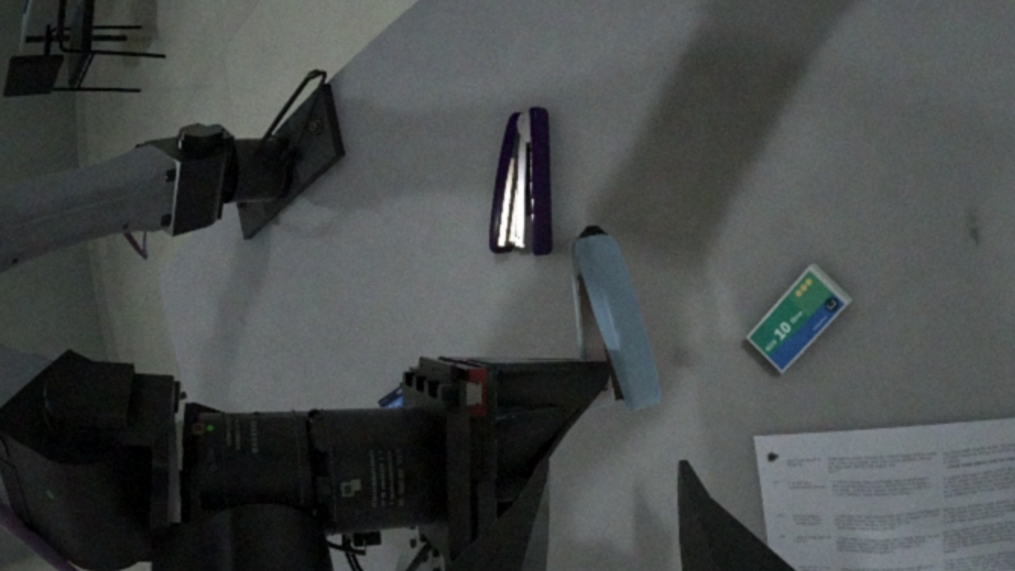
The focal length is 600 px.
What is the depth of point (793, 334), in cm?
30.0
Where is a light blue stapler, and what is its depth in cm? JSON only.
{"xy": [596, 301], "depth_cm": 29.5}
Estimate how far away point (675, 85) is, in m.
0.314
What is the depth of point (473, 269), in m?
0.422
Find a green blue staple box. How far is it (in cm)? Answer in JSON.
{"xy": [777, 331], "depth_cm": 30.4}
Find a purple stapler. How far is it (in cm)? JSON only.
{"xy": [517, 211], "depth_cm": 37.2}
